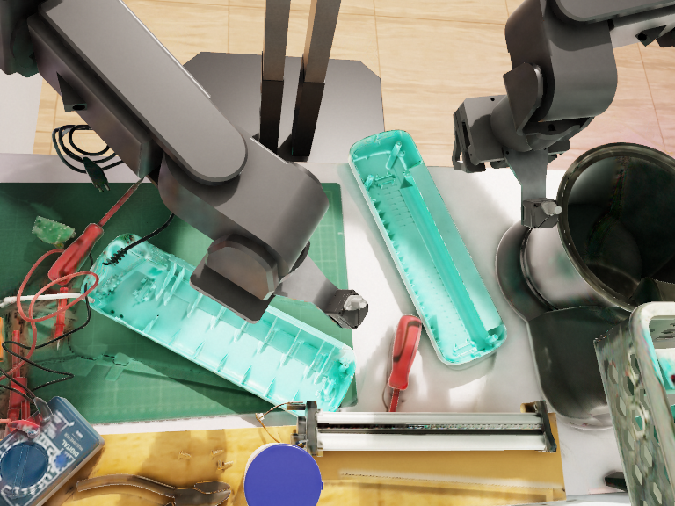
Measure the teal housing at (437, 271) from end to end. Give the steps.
Actual size ≈ 34.3 cm
Edge pixels: (370, 135), (479, 357)
Size in pixels = sqrt((479 - 370)^2 + (357 - 135)^2) = 247 px
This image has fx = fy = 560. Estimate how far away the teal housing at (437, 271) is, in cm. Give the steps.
Depth = focal length * actual size / size in pixels = 560 * 34.3 / 247 = 77.8 cm
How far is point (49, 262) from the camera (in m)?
0.69
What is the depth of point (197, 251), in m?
0.73
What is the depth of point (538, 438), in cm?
61.8
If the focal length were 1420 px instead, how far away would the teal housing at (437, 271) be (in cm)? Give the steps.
Depth = focal length * actual size / size in pixels = 1420 * 34.3 / 247 = 197.2 cm
